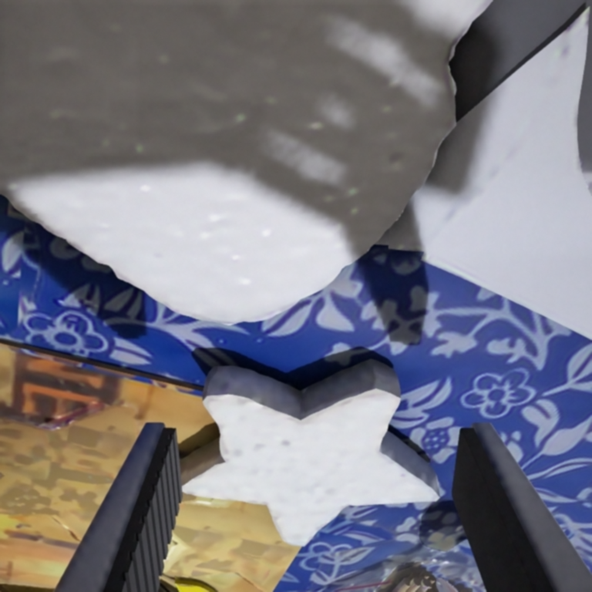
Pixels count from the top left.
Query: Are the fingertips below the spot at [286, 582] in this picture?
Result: No.
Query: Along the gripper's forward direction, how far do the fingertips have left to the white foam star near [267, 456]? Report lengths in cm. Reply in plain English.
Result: The approach-axis offset between the TCP and the white foam star near [267, 456] is 2.1 centimeters.
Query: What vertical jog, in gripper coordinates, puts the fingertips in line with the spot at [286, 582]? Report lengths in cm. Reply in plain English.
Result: The TCP, moving up or down in the tool frame to center on the spot at [286, 582], needs to go 11.6 centimeters down.
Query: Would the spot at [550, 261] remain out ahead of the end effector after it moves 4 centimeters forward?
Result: No
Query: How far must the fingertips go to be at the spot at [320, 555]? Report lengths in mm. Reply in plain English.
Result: The spot at [320, 555] lies roughly 109 millimeters from the fingertips.
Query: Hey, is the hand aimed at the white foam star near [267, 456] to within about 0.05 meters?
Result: Yes
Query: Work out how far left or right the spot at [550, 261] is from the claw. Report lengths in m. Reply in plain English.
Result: The left/right displacement of the spot at [550, 261] relative to the tool tip is 0.060 meters to the right.
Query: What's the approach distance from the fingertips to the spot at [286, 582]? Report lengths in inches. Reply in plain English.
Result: The gripper's remaining advance to be level with the spot at [286, 582] is 2.3 inches.
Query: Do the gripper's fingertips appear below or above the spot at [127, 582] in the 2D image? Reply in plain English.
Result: The gripper's fingertips appear above the spot at [127, 582] in the 2D image.
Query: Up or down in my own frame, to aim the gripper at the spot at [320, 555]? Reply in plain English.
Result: In the gripper's own frame, pointing straight at the spot at [320, 555] requires the gripper to move down.
